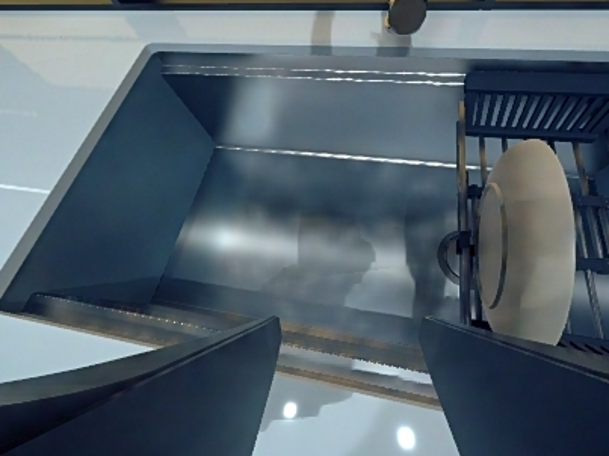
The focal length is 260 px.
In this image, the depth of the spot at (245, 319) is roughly 48.2 centimetres.
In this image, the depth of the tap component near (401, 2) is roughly 26.1 centimetres.
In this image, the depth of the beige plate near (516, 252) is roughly 16.2 centimetres.
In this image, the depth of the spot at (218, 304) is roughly 50.7 centimetres.
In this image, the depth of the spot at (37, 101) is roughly 44.2 centimetres.
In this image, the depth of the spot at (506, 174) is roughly 18.7 centimetres.
